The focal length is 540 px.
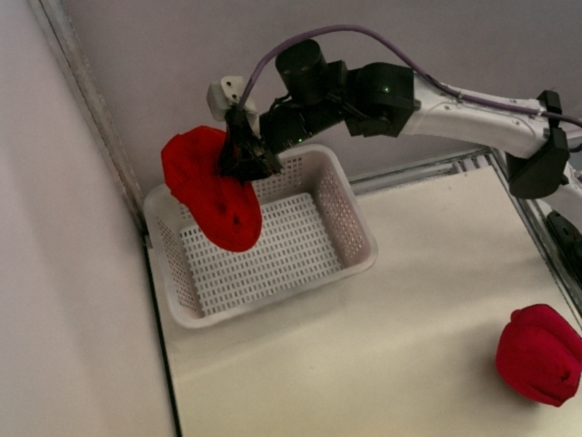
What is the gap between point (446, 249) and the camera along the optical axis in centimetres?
102.2

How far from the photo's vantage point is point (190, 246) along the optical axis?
100.4 cm

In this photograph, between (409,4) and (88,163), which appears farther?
(409,4)

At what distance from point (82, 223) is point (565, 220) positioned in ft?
2.857

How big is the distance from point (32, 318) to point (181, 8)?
44.3 centimetres

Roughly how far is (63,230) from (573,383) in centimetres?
70.4

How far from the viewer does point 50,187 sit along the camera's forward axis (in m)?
0.481

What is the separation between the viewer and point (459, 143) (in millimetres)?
1164

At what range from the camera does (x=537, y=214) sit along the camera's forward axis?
3.485 feet

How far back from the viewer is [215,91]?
62.7 centimetres

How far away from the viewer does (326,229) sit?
1029 millimetres

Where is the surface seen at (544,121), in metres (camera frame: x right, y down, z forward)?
(0.317, -0.121, 0.680)

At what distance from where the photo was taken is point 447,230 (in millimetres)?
1041

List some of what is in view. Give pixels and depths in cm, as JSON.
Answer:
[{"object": "white laundry basket", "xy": [187, 318], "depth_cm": 83.6}]

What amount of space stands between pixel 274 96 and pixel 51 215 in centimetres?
46.9

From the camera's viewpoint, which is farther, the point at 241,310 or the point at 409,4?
the point at 241,310

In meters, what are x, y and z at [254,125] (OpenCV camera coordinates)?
(-0.044, -0.110, 0.643)

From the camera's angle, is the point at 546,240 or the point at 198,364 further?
the point at 546,240
